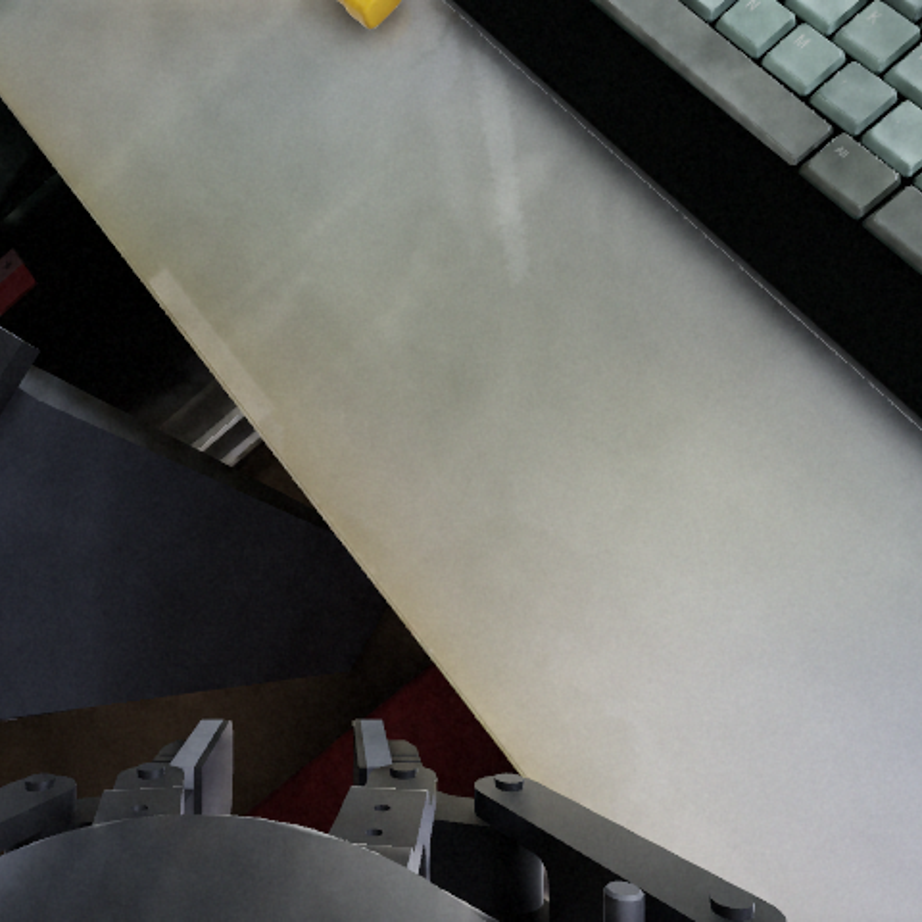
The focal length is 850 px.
Q1. where's pixel x=880, y=187 from the tool tip, lateral vertical and depth
I need it in meters.
A1. right 0.155, then up 0.144, then forward 0.030

Q2. In 3D, how far are the fingertips from pixel x=896, y=344 (meters)?
A2. 0.189

